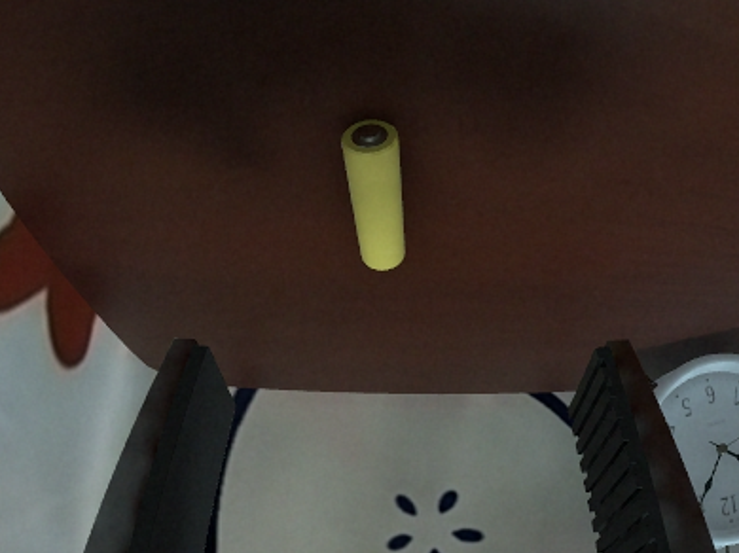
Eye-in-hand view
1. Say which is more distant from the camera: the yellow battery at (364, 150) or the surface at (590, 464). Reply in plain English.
I think the yellow battery at (364, 150).
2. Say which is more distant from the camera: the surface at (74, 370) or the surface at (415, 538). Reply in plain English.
I think the surface at (415, 538).
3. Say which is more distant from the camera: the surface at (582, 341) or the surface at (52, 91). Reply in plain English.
I think the surface at (582, 341).
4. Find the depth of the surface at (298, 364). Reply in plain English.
The depth is 25.1 cm.
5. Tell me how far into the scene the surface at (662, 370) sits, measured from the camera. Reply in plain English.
Around 25.4 cm.
